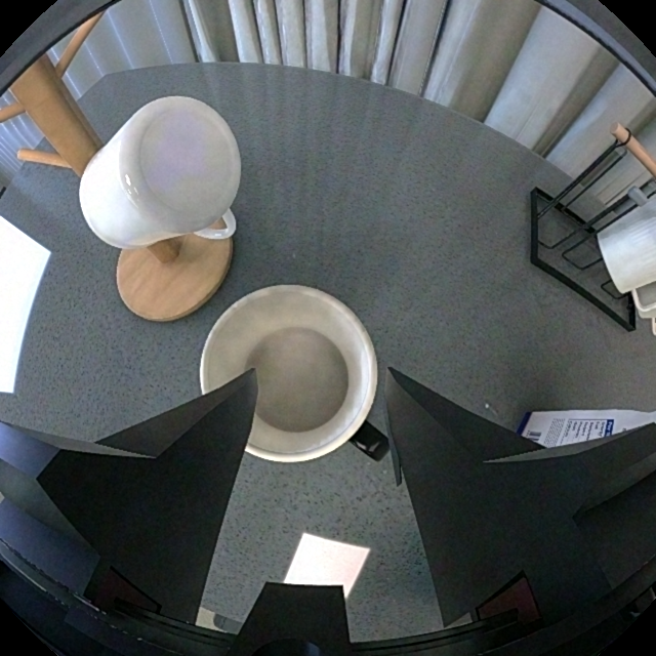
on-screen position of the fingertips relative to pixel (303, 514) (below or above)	above
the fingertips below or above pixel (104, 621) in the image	above
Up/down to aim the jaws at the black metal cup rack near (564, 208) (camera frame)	up
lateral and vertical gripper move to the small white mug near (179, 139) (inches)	left 2.5, then up 3.8
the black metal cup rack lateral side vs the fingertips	right
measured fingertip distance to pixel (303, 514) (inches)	6.9
